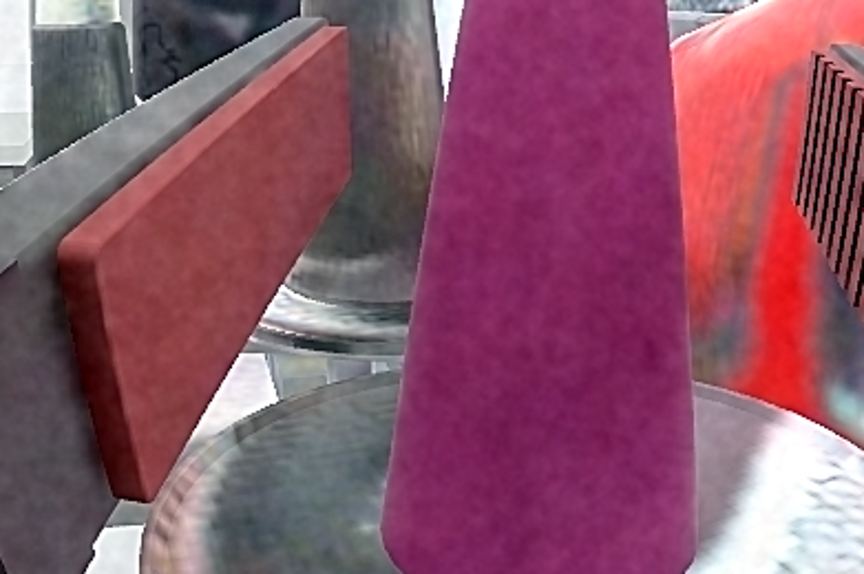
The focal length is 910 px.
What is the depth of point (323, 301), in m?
0.229
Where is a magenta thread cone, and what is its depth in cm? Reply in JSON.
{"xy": [555, 230], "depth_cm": 10.9}
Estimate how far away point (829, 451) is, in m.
0.165
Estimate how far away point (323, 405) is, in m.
0.176
